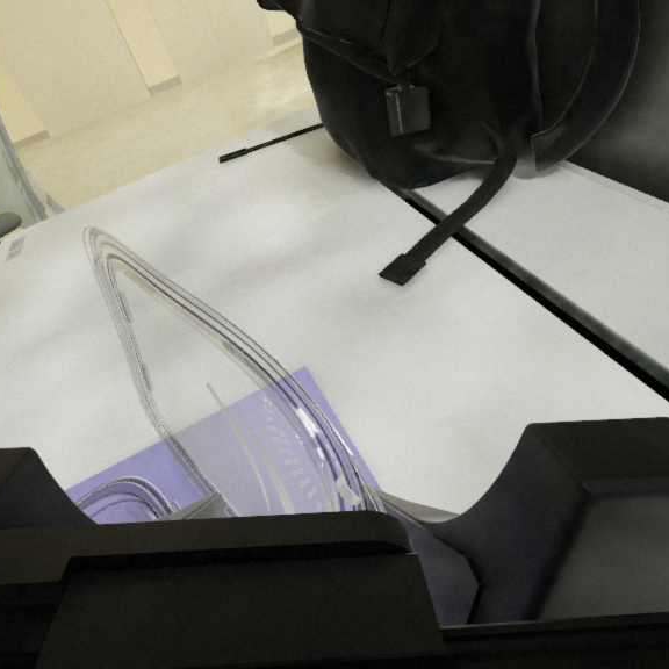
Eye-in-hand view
I need to line up with the point at (26, 391). How far sideways in cm? A rough figure will do.
left by 28
The distance from the gripper fingertips to the point at (101, 345) is what in cm? A rough figure will do. Leave out the unit.
40
How far to go forward till I'm level with the point at (591, 375) in cm? A rough figure will do. Leave out the unit.
14
